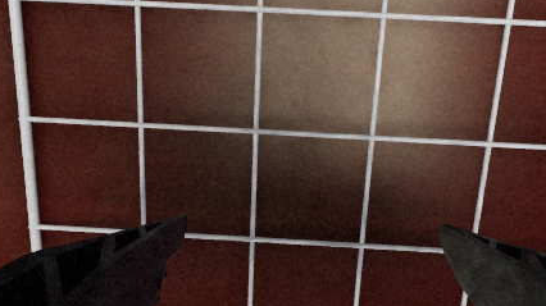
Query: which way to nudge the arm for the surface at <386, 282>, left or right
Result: The surface at <386, 282>? right.
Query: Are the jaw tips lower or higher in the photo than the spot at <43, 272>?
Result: The jaw tips are higher in the photo.
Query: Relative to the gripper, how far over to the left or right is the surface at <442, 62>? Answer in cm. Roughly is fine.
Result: For the surface at <442, 62>: 6 centimetres right.
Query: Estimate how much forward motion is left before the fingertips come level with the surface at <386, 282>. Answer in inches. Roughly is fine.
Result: Approx. 3 inches.
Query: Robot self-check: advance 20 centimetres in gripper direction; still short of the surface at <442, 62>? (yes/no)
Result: No
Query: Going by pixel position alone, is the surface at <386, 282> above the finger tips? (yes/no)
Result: No.
